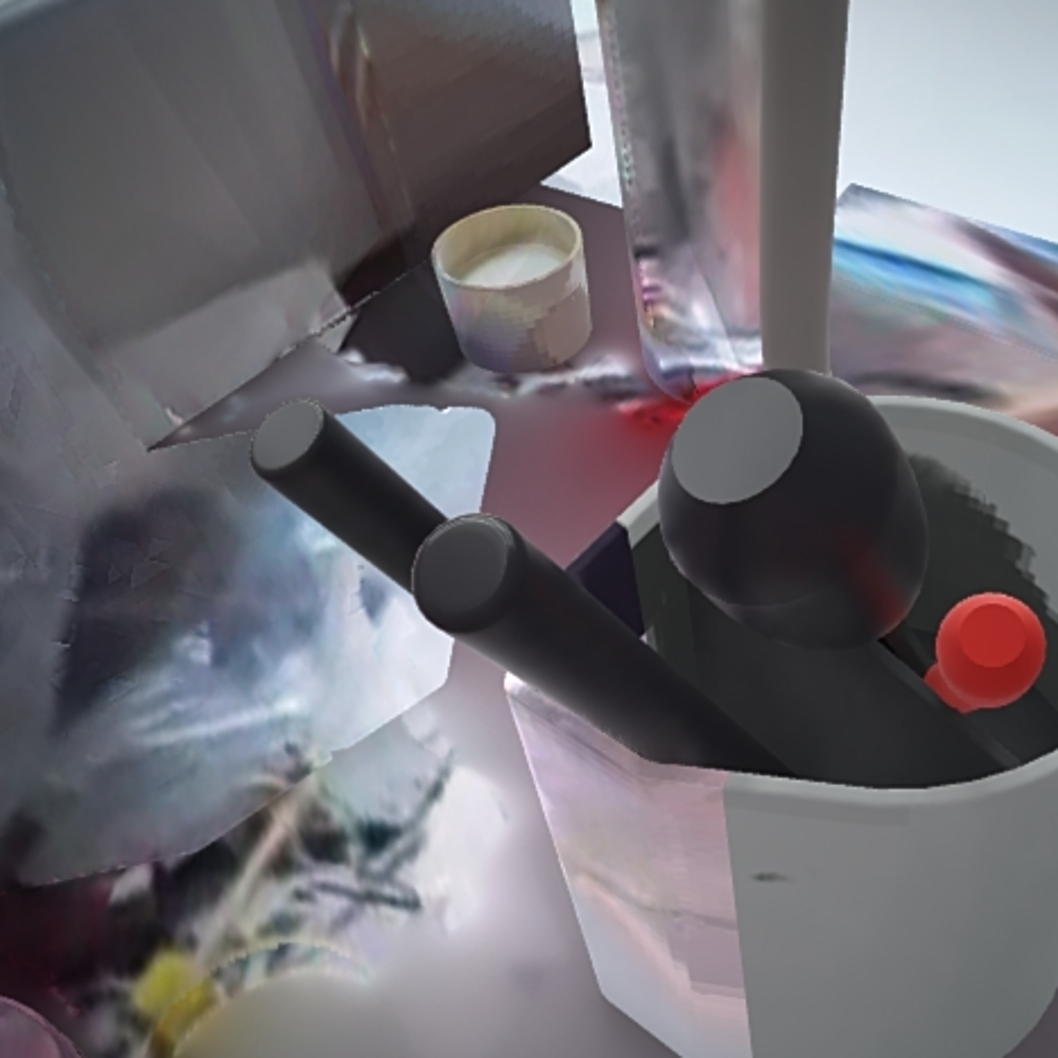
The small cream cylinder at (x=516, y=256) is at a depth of four hundred seventy-five millimetres.
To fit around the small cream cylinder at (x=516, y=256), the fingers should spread fifty-two millimetres.
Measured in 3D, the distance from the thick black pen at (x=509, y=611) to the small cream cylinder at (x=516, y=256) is three hundred seventy-nine millimetres.
